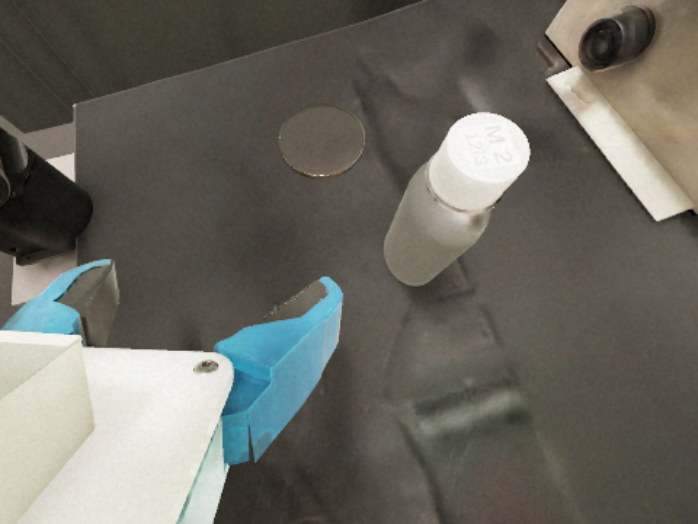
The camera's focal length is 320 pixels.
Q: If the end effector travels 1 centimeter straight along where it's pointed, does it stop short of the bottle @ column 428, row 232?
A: Yes.
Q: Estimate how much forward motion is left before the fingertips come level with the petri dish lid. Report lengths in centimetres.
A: 19 centimeters.
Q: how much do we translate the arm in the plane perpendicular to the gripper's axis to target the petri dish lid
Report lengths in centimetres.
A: Right by 4 centimeters, up by 8 centimeters.
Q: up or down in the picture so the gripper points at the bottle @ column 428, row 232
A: Up.
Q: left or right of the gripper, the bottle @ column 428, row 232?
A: Right.
